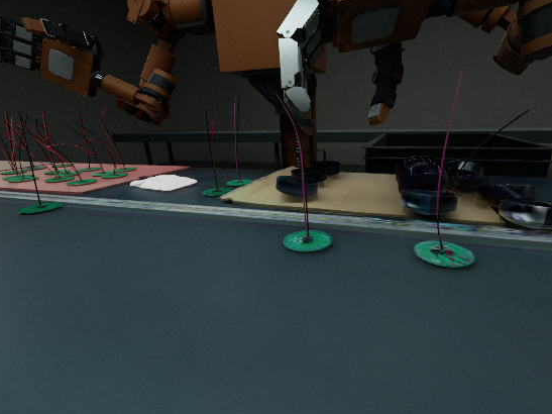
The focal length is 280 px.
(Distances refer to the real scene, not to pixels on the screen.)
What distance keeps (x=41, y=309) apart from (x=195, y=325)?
0.455 ft

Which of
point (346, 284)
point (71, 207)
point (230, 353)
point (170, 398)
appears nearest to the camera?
point (170, 398)

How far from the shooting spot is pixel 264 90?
96.5 centimetres

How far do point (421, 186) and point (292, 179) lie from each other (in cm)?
23.3

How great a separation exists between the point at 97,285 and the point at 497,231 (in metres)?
0.44

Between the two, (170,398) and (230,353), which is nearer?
(170,398)

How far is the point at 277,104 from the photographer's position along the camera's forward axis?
3.459 ft

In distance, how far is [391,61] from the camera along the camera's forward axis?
0.43 meters

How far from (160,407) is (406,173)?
39.8cm

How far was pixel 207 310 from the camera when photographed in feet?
0.78

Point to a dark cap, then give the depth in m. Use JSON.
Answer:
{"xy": [408, 198], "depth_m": 0.363}

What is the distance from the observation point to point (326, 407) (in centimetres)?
14.6

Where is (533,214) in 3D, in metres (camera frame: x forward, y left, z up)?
(0.286, -0.302, -0.009)

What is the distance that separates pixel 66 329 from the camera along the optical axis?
0.24 metres

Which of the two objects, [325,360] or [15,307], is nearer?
[325,360]

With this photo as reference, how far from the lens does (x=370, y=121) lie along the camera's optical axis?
1.486ft

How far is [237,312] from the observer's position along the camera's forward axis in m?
0.23

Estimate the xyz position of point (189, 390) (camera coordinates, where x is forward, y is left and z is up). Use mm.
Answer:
(169, 47, -104)
